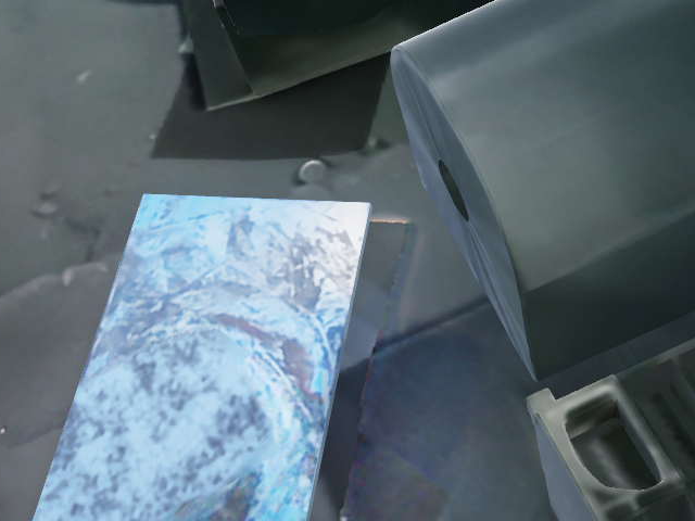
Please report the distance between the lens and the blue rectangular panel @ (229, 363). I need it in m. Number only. 0.708
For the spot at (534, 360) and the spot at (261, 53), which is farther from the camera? spot at (261, 53)
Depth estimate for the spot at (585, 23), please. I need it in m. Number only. 0.423
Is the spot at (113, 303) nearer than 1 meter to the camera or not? Yes.
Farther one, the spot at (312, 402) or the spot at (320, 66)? spot at (320, 66)
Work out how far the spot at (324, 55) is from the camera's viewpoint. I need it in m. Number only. 0.900
